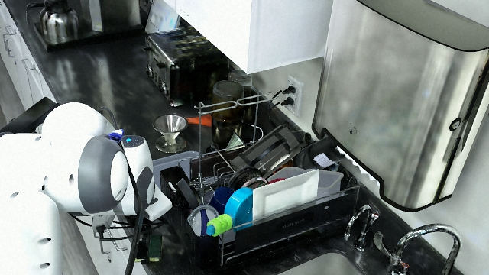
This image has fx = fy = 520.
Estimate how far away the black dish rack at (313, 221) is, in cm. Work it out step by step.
Real size ≈ 42.0 cm
Edge pixels: (213, 270), (358, 193)
Apparent size = √((358 - 213)² + (270 - 193)²) = 164 px
Distance from the camera = focal length · real size / apparent size = 520 · 42.0 / 164 = 133.2 cm
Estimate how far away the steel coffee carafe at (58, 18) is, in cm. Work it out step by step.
Real size ≈ 20.6 cm
Edge pixels: (26, 18), (77, 18)
Apparent size = 77 - 26 = 51 px
Distance from the camera = focal length · real size / apparent size = 520 · 20.6 / 51 = 210.0 cm
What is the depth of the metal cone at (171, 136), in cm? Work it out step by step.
Real size ≈ 13.1 cm
Edge pixels: (168, 113), (174, 152)
Apparent size = √((174 - 168)² + (152 - 113)²) = 39 px
Distance from the camera = focal length · real size / apparent size = 520 · 13.1 / 39 = 174.7 cm
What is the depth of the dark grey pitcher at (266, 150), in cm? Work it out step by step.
Real size ≈ 9.3 cm
Edge pixels: (258, 140), (278, 167)
Apparent size = √((278 - 258)² + (167 - 140)²) = 34 px
Distance from the camera = focal length · real size / apparent size = 520 · 9.3 / 34 = 142.2 cm
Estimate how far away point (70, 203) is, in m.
0.69
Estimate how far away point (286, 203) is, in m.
1.28
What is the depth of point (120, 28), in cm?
233.3
